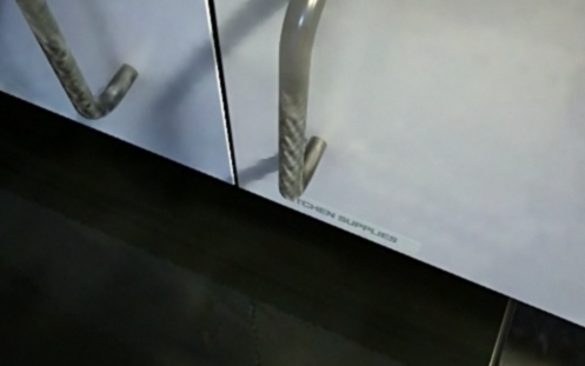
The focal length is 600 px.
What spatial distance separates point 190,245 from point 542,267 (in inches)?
9.32

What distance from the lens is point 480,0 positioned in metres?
0.148

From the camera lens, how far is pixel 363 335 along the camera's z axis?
0.385 m

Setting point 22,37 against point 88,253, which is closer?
point 22,37

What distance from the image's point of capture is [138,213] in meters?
0.419

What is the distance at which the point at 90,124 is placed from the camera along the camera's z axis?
320mm

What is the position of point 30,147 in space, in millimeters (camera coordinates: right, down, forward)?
(-192, -26, 440)

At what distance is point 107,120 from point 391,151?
0.157 m

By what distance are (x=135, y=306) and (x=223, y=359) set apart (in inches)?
2.66

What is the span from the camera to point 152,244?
40.9cm

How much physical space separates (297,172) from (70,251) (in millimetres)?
263

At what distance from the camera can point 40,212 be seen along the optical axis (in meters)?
0.417

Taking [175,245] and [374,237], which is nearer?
[374,237]

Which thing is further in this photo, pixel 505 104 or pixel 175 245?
pixel 175 245

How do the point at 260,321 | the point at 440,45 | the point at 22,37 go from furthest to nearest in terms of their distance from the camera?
the point at 260,321 > the point at 22,37 > the point at 440,45

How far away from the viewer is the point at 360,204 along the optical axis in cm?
26.8

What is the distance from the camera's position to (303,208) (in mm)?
299

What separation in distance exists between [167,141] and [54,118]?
0.195 meters

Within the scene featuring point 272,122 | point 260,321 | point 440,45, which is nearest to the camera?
point 440,45

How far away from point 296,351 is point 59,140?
0.759ft

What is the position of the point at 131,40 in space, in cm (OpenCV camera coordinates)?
(-6.2, -5.4, 23.1)

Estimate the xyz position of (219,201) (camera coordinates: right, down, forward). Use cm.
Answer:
(-5.2, 1.3, 42.5)

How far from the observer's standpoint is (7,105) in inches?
17.93
